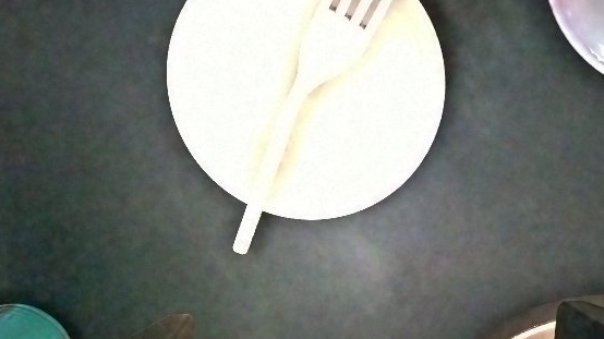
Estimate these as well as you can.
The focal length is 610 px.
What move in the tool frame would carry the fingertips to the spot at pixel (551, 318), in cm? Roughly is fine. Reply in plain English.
The TCP reaches the spot at pixel (551, 318) after a tool-frame translation of 8 cm to the right, 5 cm down and 11 cm forward.

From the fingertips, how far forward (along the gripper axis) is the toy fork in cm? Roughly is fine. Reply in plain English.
The toy fork is 11 cm ahead.

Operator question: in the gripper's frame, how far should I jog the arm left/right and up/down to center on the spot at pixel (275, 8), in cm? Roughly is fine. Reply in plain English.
In the gripper's own frame, pointing the fingers straight at the spot at pixel (275, 8) calls for a shift of 2 cm to the left and 6 cm up.

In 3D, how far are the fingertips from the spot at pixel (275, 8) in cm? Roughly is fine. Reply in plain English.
It's 14 cm.

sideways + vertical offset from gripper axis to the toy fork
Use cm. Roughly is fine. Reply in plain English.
Shift 1 cm to the left and 5 cm up.

